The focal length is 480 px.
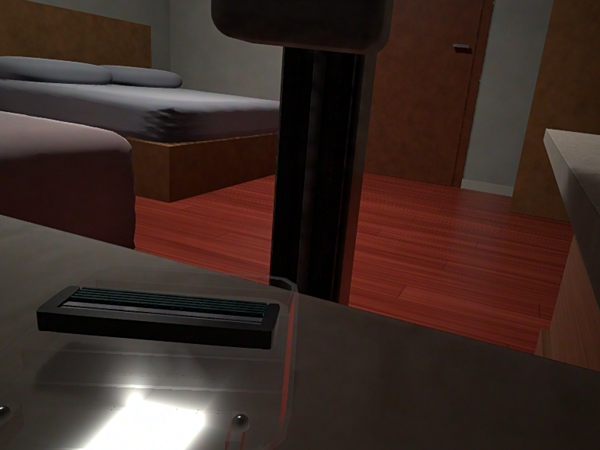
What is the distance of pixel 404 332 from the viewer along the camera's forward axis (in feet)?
0.34

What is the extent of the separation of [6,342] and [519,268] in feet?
6.83

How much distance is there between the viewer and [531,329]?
1410mm

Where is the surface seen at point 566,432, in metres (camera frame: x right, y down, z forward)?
(0.044, 0.034, 0.073)

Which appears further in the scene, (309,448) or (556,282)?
(556,282)

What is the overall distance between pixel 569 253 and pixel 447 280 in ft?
2.23

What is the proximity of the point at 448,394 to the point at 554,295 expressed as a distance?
6.081 ft

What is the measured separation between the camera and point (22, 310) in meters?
0.10

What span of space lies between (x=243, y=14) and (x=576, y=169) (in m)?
0.33

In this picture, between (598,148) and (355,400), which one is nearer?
(355,400)

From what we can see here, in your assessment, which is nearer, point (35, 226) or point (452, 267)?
point (35, 226)

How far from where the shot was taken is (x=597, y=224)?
0.748ft

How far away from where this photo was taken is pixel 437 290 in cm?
164.7

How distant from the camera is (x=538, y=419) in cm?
7.6

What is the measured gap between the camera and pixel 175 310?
9.0 centimetres

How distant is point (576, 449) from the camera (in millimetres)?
69

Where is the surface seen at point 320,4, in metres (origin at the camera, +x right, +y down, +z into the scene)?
(0.020, -0.197, 0.430)

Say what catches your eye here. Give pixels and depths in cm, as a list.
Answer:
- clear cartridge packet [136, 338]: 8.5 cm
